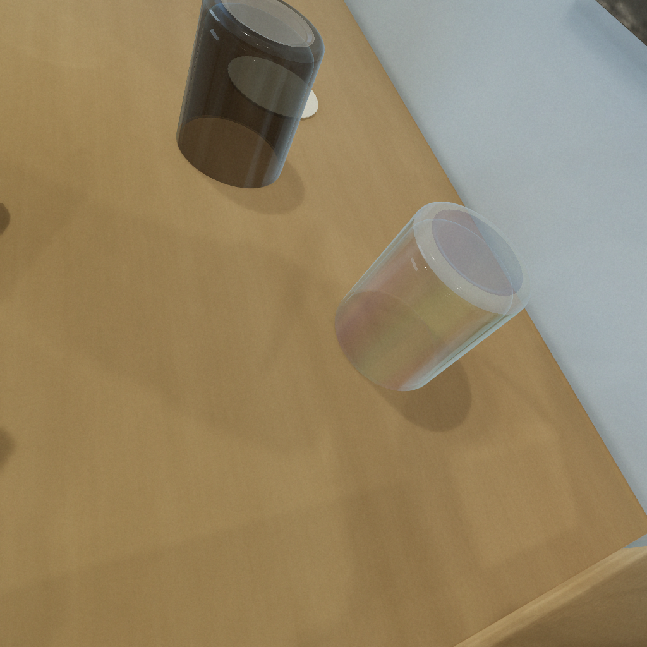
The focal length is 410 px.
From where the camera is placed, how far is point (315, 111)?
13.98 inches

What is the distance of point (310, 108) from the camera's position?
0.354 m

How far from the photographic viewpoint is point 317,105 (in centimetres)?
36.2

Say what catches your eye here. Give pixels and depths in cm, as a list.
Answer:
- translucent cup [233,100]: 22.2 cm
- clear iridescent cup [482,273]: 18.4 cm

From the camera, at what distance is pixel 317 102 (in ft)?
1.198

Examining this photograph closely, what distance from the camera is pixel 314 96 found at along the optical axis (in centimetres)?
36.8

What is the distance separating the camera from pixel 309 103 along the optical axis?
35.9cm
